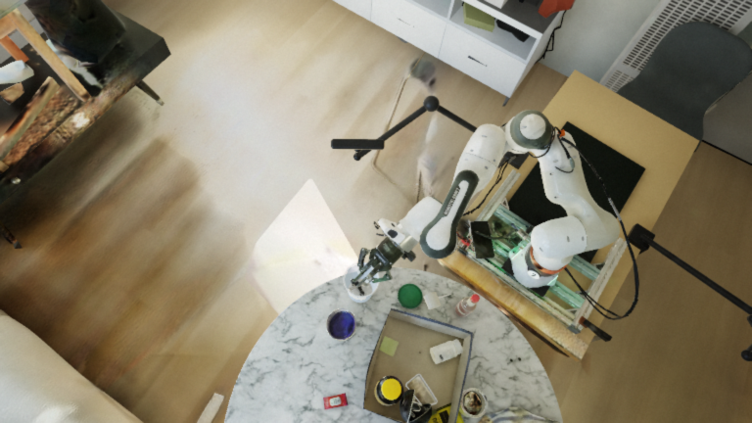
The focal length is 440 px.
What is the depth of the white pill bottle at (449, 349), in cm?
138.9
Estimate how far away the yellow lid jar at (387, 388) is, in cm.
122.6
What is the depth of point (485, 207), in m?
1.685
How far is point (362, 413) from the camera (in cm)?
136.1
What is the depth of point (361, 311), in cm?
149.3
